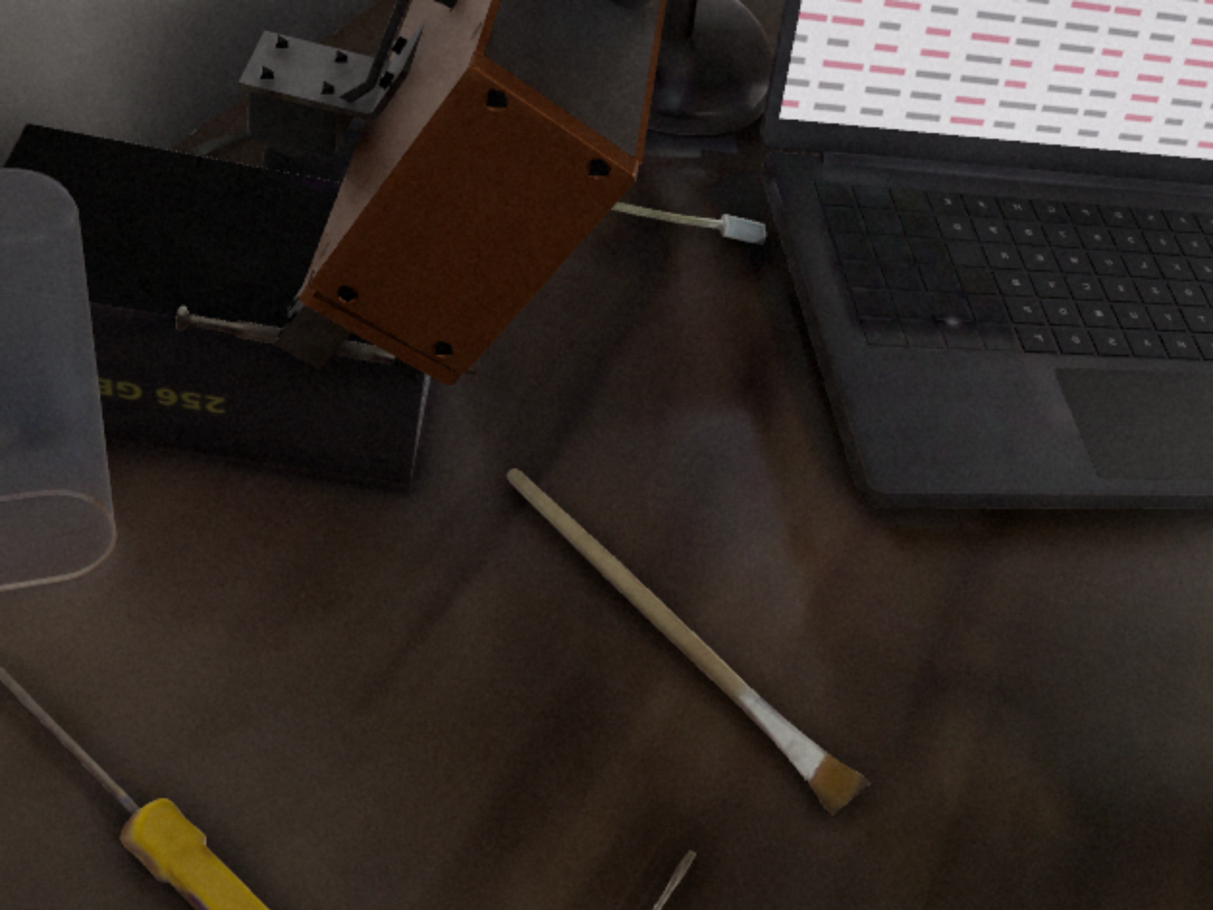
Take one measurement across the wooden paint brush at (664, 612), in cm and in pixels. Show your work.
Physical span ≈ 15.2 cm
Endpoints: (555, 503), (852, 800)
Apparent span = √((852 - 555)² + (800 - 503)²) = 420 px
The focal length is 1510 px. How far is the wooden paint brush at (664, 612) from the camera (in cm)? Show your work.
Depth = focal length · physical span / apparent span = 1510 · 15.2 / 420 = 54.6 cm
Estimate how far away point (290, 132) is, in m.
0.41
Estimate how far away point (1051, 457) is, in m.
0.63
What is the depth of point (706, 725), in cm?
51.0
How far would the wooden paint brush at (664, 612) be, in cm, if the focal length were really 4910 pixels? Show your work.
Depth = focal length · physical span / apparent span = 4910 · 15.2 / 420 = 177.7 cm
